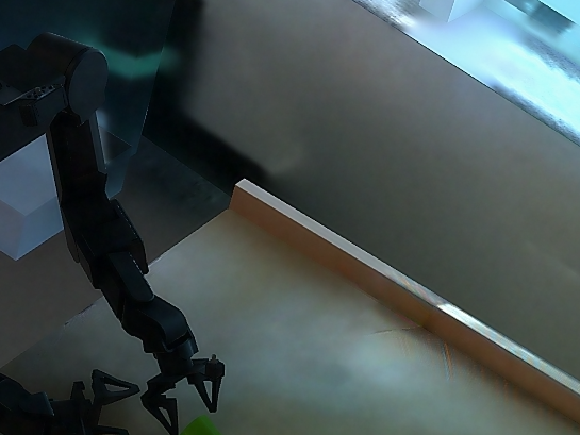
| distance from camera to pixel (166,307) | 4.2 m |
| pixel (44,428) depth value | 4.0 m |
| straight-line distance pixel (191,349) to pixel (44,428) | 0.3 m |
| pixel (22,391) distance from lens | 4.0 m |
